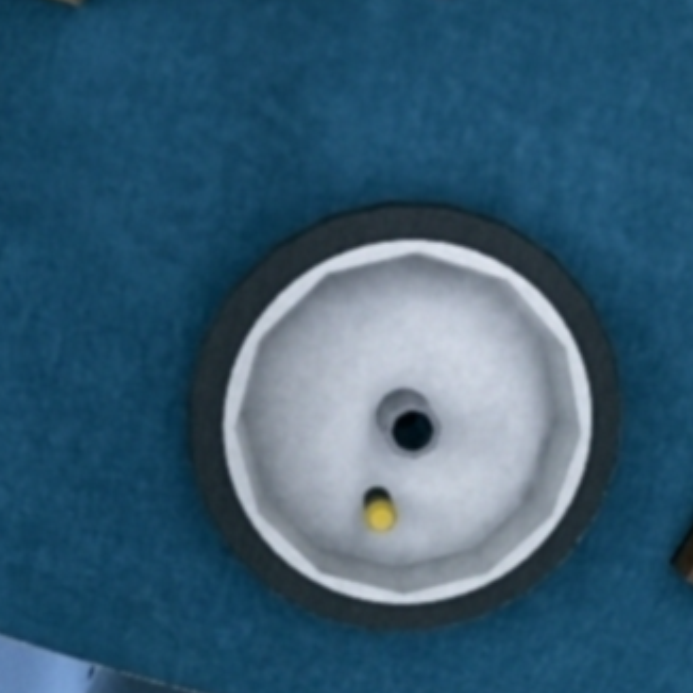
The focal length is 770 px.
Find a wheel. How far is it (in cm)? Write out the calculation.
Position in the image: (328, 341)
Edges: (187, 415), (622, 415)
Span in pixels = 622 − 187 = 435 px
Physical span ≈ 13.8 cm
Depth = focal length × physical span / span in pixels = 770 × 13.8 / 435 = 24.4 cm
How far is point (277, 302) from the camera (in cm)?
22.7
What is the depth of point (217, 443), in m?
0.24
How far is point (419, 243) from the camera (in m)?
0.22
